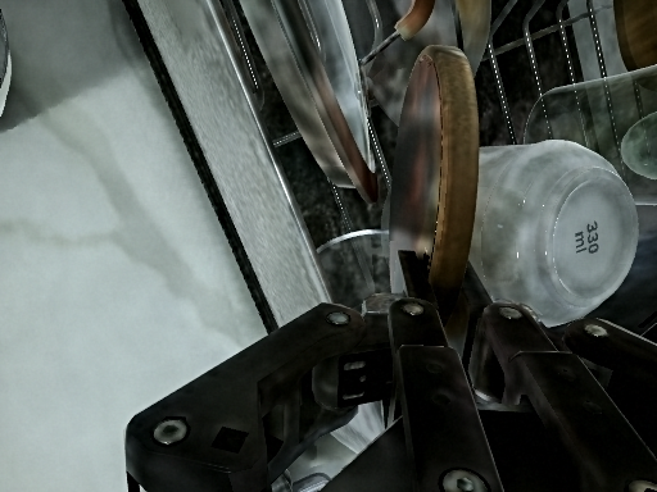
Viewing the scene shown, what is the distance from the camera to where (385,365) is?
12.1 centimetres

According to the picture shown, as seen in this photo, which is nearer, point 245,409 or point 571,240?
point 245,409

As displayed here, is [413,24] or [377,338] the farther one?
[413,24]

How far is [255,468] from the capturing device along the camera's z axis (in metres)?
0.080

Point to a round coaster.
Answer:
[443, 215]

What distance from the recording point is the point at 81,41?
25.2cm

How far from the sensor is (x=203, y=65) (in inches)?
6.90

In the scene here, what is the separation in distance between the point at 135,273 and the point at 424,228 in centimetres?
17.7

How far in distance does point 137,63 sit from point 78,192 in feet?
0.235

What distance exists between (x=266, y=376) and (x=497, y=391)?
6.2cm

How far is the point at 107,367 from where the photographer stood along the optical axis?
10.64 inches

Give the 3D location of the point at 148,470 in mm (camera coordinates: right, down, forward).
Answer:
(-28, 35, 80)

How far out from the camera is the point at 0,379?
24.9cm

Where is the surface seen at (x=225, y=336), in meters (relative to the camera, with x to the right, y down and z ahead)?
(-0.059, 0.052, 0.299)

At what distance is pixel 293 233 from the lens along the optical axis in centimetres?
17.8

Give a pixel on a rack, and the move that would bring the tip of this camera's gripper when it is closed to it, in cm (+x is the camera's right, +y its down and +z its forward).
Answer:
[294,267], offset (-4.4, -0.3, 2.0)

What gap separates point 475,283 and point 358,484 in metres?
0.080

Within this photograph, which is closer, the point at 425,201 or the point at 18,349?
the point at 425,201

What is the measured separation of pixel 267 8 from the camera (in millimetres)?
126
